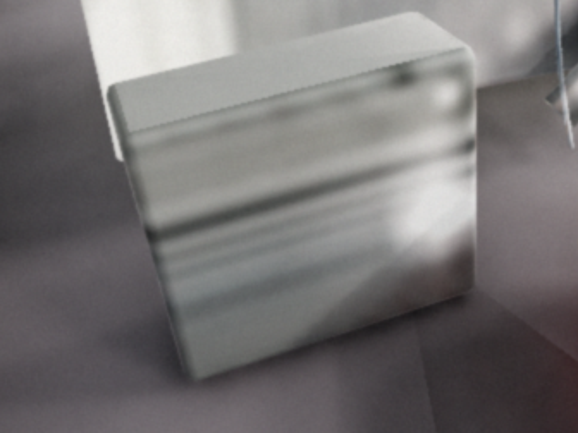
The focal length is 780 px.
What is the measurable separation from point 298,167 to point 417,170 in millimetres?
33

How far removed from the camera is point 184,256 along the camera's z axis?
19.4cm

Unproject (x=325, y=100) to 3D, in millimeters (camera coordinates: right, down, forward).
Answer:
(9, -27, 183)

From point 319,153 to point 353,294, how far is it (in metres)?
0.047

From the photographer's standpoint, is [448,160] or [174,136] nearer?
[174,136]

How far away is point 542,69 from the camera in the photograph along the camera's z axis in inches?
11.54

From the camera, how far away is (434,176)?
0.204 meters

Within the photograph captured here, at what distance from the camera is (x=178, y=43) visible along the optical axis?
0.812ft

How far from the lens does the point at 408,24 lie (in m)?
0.207

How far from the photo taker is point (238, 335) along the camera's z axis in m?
0.212

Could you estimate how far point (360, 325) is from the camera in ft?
0.737

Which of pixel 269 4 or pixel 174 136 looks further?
pixel 269 4

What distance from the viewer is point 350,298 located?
0.713 feet

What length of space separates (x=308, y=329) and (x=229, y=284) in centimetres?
3.0

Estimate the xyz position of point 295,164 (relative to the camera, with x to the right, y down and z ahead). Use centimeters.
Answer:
(0.1, -1.3, 18.9)

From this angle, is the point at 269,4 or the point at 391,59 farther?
the point at 269,4

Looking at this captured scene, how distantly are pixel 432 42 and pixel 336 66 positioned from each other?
0.026 meters
